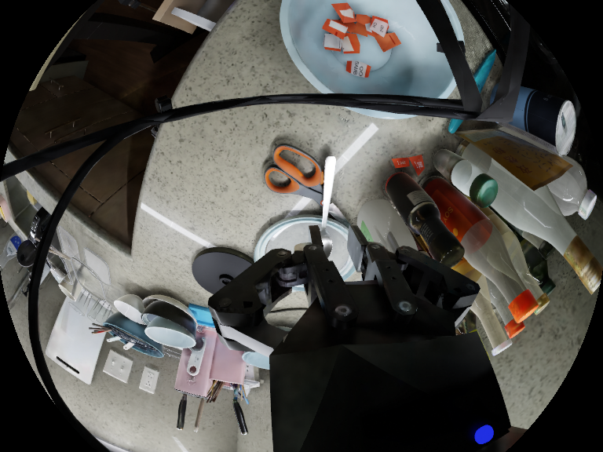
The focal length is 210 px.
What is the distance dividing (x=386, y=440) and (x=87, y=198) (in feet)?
2.42

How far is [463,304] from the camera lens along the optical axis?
77 millimetres

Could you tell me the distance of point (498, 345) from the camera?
0.13 m

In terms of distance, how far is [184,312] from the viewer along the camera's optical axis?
46.0 cm

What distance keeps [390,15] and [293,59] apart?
0.15m

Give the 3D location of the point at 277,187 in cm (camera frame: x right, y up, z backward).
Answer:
(-3.3, 5.3, -28.7)

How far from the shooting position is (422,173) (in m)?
0.29

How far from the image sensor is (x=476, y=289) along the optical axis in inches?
3.07

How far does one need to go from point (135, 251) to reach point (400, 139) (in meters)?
0.56

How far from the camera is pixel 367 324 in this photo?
0.07 m

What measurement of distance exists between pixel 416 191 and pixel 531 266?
254 millimetres

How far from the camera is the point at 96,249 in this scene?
1.222 feet

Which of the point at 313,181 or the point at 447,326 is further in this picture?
the point at 313,181

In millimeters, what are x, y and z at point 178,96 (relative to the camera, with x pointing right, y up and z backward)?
(-164, 173, -208)

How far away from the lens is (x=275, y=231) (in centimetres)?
33.3

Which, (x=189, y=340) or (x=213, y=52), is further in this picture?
(x=189, y=340)
